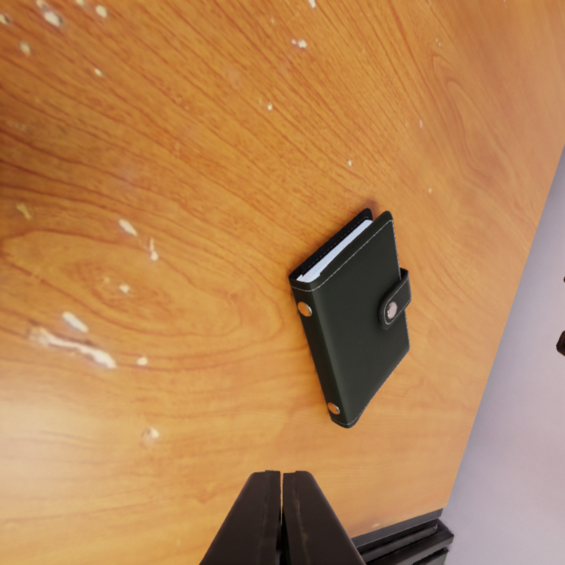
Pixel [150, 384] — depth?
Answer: 17.9 cm
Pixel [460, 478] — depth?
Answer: 56.2 cm
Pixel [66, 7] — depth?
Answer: 12.9 cm
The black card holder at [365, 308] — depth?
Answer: 25.1 cm
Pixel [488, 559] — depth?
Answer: 52.4 cm
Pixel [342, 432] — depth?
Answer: 29.8 cm
